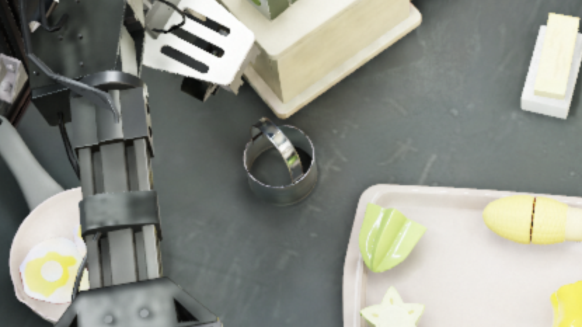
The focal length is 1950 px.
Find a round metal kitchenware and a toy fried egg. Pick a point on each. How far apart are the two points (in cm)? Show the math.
Round metal kitchenware: at (300, 184), depth ≈ 154.0 cm
Toy fried egg: at (39, 281), depth ≈ 151.1 cm
Difference in the image plane ≈ 21.5 cm
Depth difference = 154.0 - 151.1 = 2.9 cm
Total distance = sqrt(difference in the image plane^2 + depth difference^2) = sqrt(21.5^2 + 2.9^2) = 21.7 cm
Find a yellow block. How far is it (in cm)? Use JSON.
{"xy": [553, 69], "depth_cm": 157.0}
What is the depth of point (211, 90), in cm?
137.3
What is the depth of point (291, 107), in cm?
159.4
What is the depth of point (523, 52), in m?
1.614
